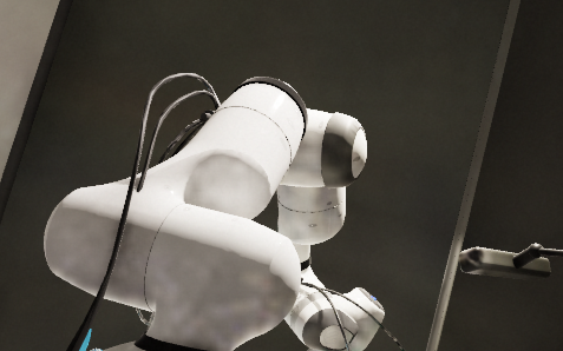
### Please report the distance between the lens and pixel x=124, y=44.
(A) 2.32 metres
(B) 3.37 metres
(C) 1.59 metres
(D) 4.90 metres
(A)

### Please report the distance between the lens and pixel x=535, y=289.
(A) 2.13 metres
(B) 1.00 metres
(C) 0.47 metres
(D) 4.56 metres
(A)

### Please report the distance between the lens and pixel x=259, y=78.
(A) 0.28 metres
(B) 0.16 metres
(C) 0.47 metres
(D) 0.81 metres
(D)

